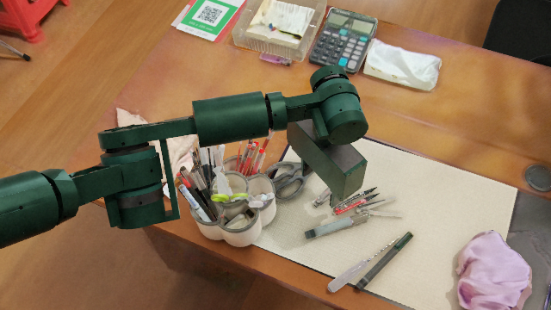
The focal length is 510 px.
Relative to the camera, the pale lavender handled screwdriver at (338, 282) sits at a depth of 888 millimeters.
Measured from the camera, the purple cloth at (486, 283) is 836 millimeters away.
The calculator at (337, 36) appears at a camera distance of 1186 millimeters.
Point (426, 176) is at a depth of 1011 millimeters.
Of point (336, 99) and the qr code card at (209, 15), the one sitting further away is the qr code card at (209, 15).
The white tissue pack at (399, 66) is at a depth of 1113 millimeters.
The camera sees point (423, 79) at a depth of 1116 millimeters.
